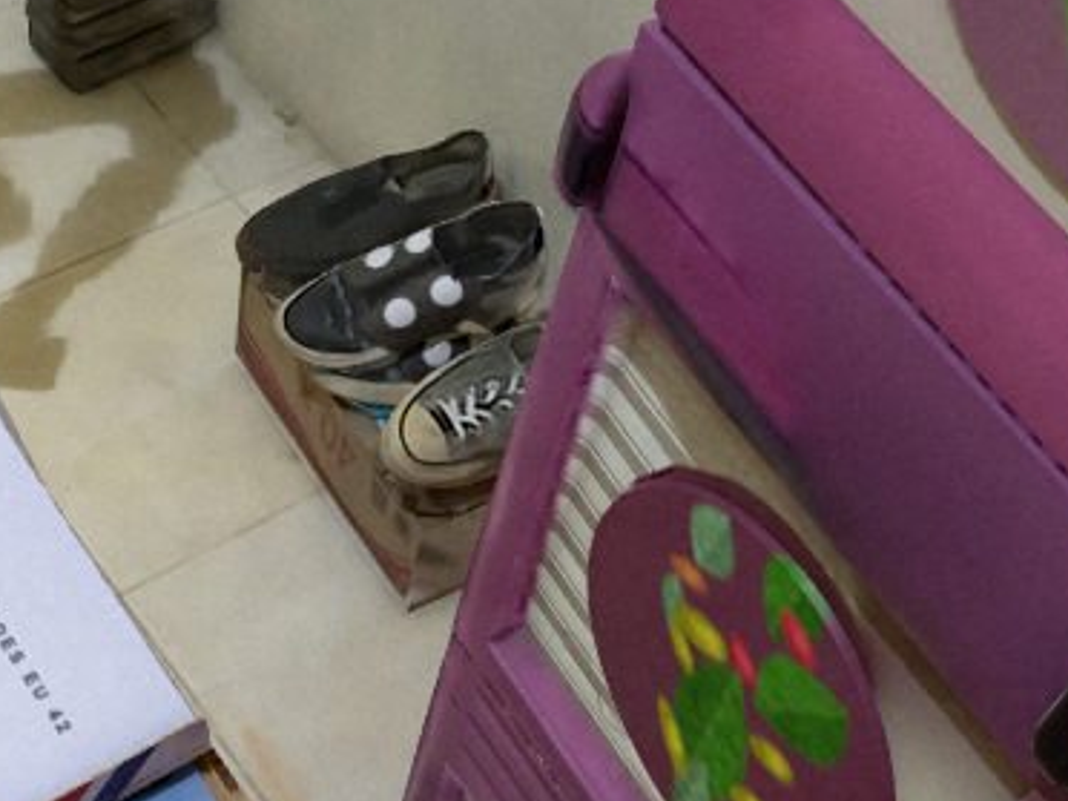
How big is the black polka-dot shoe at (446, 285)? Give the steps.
Physical size ≈ 26.4 cm
Endpoints: (290, 350), (548, 244)
Size in pixels = √((548 - 290)² + (350 - 244)²) = 279 px
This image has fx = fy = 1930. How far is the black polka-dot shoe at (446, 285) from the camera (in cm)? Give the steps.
Depth = focal length × physical size / size in pixels = 1930 × 26.4 / 279 = 182.6 cm
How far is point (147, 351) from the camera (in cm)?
212.0
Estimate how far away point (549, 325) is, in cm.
102.4
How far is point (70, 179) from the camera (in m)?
2.239
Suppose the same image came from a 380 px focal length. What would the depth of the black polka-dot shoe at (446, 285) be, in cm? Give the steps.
Depth = focal length × physical size / size in pixels = 380 × 26.4 / 279 = 36.0 cm
